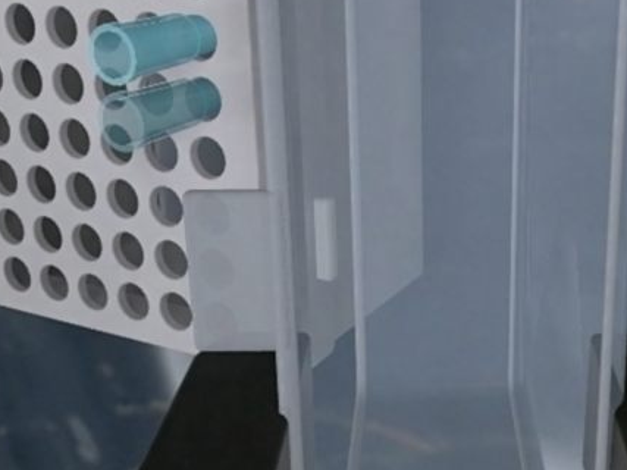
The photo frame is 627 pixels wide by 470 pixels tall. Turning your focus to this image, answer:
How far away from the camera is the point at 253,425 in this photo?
8.5cm

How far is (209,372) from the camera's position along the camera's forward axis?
0.309 feet

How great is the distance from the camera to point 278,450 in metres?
0.081

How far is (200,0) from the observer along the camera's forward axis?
0.166m

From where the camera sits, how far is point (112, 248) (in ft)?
0.645

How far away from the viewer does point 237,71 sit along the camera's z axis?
0.166 metres

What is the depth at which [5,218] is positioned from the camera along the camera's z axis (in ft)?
0.729

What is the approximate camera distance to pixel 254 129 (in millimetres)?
168
